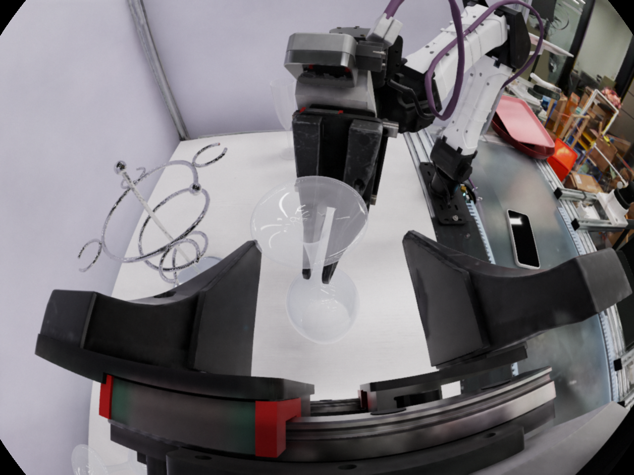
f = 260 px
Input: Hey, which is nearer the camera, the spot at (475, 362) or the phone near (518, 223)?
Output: the spot at (475, 362)
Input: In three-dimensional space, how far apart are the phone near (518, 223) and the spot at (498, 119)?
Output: 58.4 cm
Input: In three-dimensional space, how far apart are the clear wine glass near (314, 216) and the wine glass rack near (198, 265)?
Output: 38.5 cm
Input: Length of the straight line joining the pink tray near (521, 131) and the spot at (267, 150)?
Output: 90.1 cm
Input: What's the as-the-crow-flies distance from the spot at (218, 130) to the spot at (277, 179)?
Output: 37.6 cm
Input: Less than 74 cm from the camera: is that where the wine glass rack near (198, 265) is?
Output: yep
